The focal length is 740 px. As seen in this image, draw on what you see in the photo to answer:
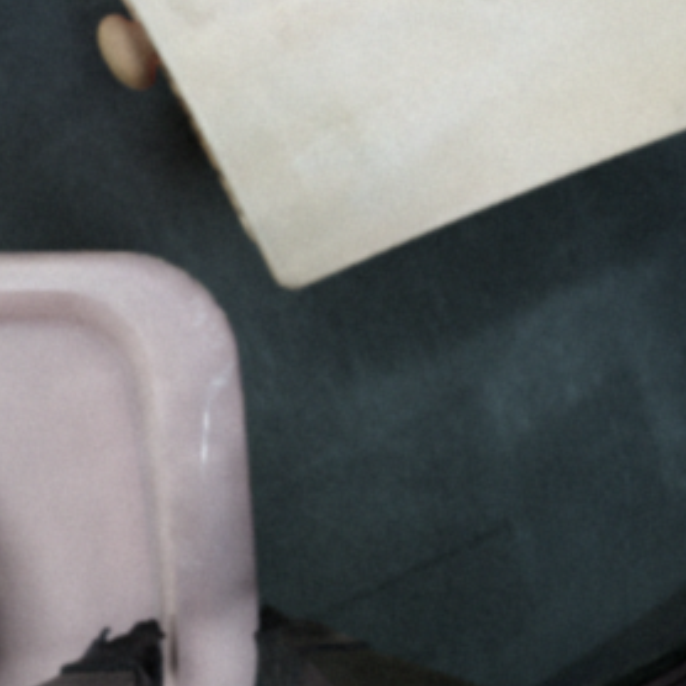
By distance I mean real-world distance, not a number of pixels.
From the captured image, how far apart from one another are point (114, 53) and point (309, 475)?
7.11 inches

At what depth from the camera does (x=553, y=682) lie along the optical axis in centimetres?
35.4

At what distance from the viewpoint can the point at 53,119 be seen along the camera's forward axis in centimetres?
25.0

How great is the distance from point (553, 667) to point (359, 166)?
29.2 centimetres

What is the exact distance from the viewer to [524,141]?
0.171 metres

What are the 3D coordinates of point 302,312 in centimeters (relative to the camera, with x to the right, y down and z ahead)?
(-1.5, -1.2, 28.4)

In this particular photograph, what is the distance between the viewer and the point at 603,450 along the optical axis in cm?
32.1

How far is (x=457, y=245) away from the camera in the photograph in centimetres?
28.8

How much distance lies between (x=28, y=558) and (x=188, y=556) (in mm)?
33

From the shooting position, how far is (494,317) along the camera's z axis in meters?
0.298

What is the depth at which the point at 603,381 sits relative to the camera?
1.027 ft

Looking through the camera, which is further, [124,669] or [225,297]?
[225,297]

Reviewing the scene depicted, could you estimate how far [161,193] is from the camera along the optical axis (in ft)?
0.866

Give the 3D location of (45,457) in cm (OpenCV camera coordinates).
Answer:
(-5.1, 1.9, 12.1)

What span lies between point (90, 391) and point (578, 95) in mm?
132
